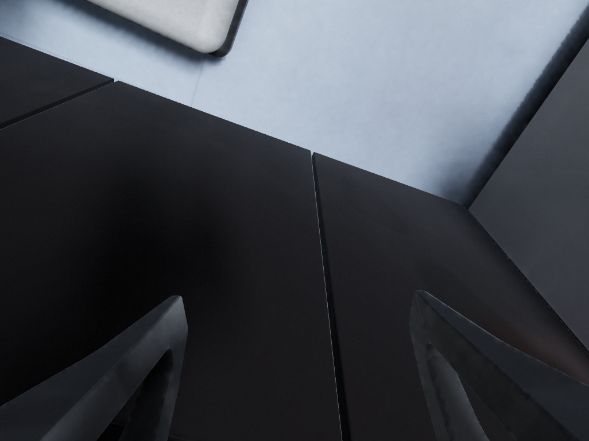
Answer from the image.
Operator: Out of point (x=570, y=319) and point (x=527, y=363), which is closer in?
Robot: point (x=527, y=363)
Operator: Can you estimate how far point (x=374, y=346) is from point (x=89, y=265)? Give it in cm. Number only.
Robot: 27.4
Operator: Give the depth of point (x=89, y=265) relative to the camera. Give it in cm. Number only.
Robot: 33.4
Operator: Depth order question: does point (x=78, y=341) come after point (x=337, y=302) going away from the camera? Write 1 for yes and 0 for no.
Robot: 0
